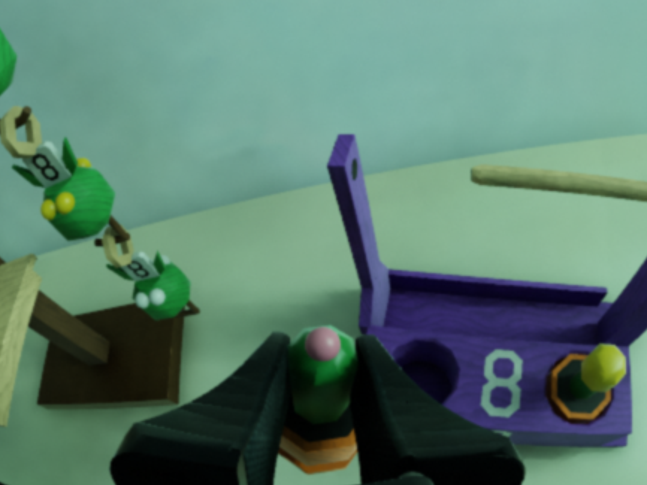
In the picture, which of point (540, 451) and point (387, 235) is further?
point (387, 235)

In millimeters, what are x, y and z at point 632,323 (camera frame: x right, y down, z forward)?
(202, 51, 195)

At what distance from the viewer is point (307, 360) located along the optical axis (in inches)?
4.11

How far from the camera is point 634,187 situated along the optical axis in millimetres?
130

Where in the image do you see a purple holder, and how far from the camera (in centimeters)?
(517,335), 25.8 centimeters

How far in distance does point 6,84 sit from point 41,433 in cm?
35.4

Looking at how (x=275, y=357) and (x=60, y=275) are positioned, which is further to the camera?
(x=60, y=275)

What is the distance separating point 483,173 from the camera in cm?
15.3

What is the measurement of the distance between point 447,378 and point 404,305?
6.9cm

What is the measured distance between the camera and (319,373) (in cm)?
10.3

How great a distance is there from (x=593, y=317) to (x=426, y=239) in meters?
0.16

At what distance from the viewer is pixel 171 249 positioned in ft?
1.32

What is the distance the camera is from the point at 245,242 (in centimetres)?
38.3

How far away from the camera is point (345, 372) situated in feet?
0.34

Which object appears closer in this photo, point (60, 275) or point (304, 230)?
point (304, 230)

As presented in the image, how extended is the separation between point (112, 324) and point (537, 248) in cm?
39.8

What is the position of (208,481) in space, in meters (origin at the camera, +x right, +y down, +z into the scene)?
(-0.018, 0.037, 0.051)

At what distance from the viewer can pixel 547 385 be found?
0.20 metres
